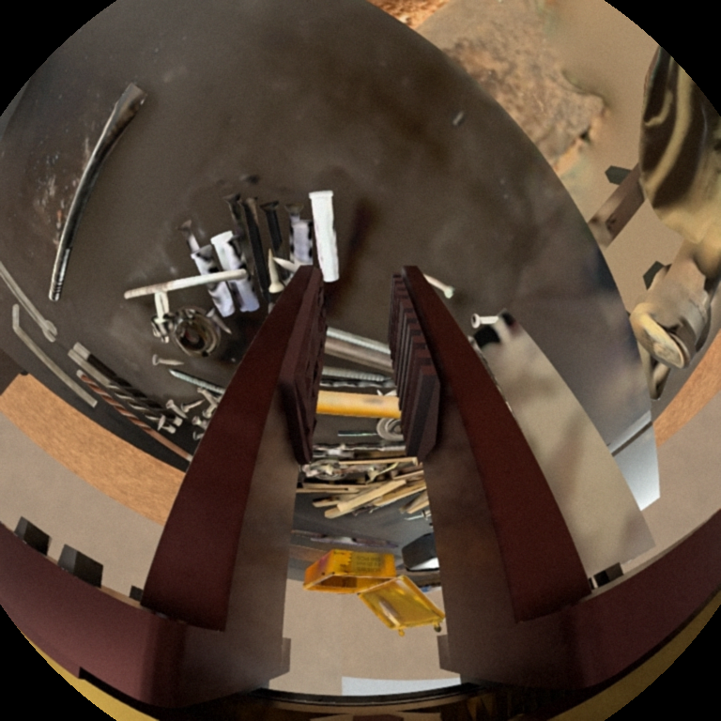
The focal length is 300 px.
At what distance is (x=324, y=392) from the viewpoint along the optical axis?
6.30 inches

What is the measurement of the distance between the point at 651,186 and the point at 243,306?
1.355 feet

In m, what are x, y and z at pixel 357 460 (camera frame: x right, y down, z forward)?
(-0.002, 0.072, 0.207)

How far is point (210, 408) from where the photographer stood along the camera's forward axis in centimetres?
17.6

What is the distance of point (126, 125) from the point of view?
72 millimetres

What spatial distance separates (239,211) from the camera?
0.354ft

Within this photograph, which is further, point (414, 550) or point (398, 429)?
point (414, 550)

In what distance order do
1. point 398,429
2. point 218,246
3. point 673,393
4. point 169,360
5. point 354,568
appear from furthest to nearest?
point 673,393
point 354,568
point 398,429
point 169,360
point 218,246

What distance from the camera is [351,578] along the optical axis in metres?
0.46

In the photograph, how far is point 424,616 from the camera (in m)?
0.35

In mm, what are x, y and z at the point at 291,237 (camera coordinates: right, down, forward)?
(-29, -51, 115)

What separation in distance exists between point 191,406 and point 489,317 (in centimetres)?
18.7

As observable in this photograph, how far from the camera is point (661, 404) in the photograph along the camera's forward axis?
1.278 feet

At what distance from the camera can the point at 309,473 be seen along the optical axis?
219mm

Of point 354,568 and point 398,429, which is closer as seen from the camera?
point 398,429

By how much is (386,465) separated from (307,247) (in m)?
0.16

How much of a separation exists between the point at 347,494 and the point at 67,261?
0.27 m
